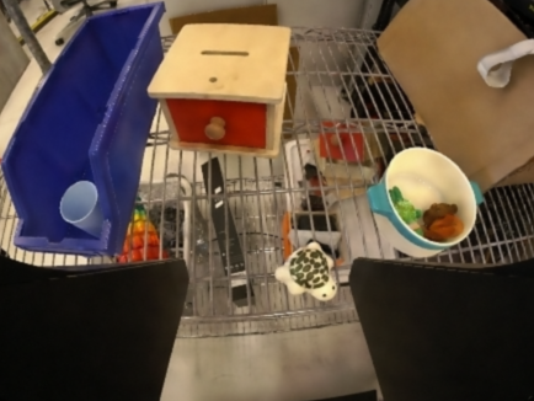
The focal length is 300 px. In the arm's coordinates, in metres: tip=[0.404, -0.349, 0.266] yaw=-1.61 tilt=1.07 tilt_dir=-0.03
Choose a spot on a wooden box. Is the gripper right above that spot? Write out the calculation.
Wooden box: pixel (239, 63)
Spot straight below the gripper: (264, 319)
Gap right in the picture ≈ -0.028 m
Gap up in the picture ≈ 0.259 m
Picture right, in the arm's axes = (cos(yaw), sin(yaw)) = (cos(-1.61), sin(-1.61)) = (-0.039, -0.999)
Picture up, in the arm's axes = (-sin(yaw), cos(yaw)) = (0.999, -0.039)
Move = gap right · picture right + gap up · picture up = -0.028 · (-0.039, -0.999) + 0.259 · (0.999, -0.039) = (0.260, 0.018) m
New position = tip + move = (0.404, -0.349) + (0.260, 0.018) = (0.664, -0.331) m
Length of the move = √(0.260² + 0.018²) = 0.261 m
Lined up (within 0.02 m)? 0.261 ≥ 0.02, so no
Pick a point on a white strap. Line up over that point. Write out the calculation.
White strap: pixel (532, 46)
Spot straight below the gripper: (264, 319)
Gap right in the picture ≈ 0.324 m
Gap up in the picture ≈ 0.246 m
Picture right, in the arm's axes = (cos(yaw), sin(yaw)) = (cos(-1.61), sin(-1.61)) = (-0.039, -0.999)
Picture up, in the arm's axes = (-sin(yaw), cos(yaw)) = (0.999, -0.039)
Move = gap right · picture right + gap up · picture up = 0.324 · (-0.039, -0.999) + 0.246 · (0.999, -0.039) = (0.233, -0.333) m
New position = tip + move = (0.404, -0.349) + (0.233, -0.333) = (0.637, -0.682) m
Length of the move = √(0.233² + (-0.333)²) = 0.406 m
Lined up already (within 0.02 m)? 0.406 ≥ 0.02, so no
